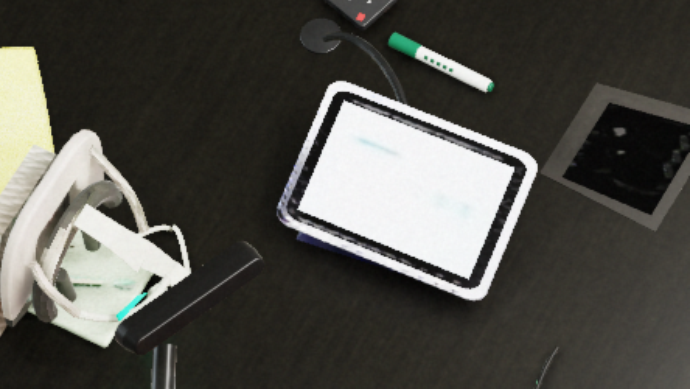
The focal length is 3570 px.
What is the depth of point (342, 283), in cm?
430.4
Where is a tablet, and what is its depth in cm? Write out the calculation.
Position in the image: (417, 173)
Edges: (301, 152), (510, 234)
Size in pixels = √((510 − 301)² + (234 − 152)²) = 225 px
True size ≈ 27.4 cm
Distance = focal length × true size ÷ size in pixels = 3570 × 27.4 ÷ 225 = 434.7 cm
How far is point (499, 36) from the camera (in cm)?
447.5
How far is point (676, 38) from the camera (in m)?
4.45
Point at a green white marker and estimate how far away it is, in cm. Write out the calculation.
Position in the image: (420, 55)
Edges: (418, 51), (492, 88)
Size in pixels = √((492 − 418)² + (88 − 51)²) = 83 px
True size ≈ 10.5 cm
Distance = focal length × true size ÷ size in pixels = 3570 × 10.5 ÷ 83 = 451.6 cm
